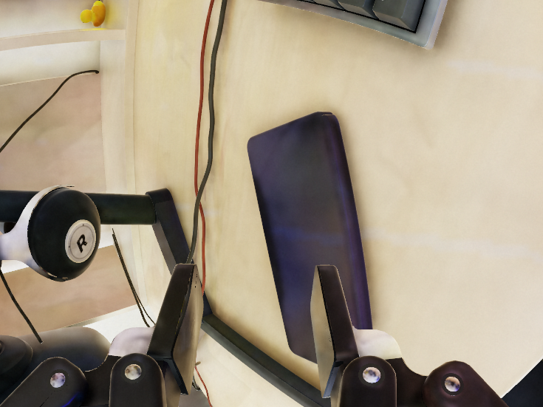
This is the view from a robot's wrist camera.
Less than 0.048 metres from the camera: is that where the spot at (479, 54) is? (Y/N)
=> N
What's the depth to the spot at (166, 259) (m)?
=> Approximately 0.417 metres.
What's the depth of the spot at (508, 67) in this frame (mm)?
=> 100 millimetres or so.
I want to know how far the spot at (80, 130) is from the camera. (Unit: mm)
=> Around 642 millimetres.
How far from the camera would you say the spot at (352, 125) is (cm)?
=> The depth is 17.4 centimetres.
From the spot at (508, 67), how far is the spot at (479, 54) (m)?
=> Roughly 0.014 metres.
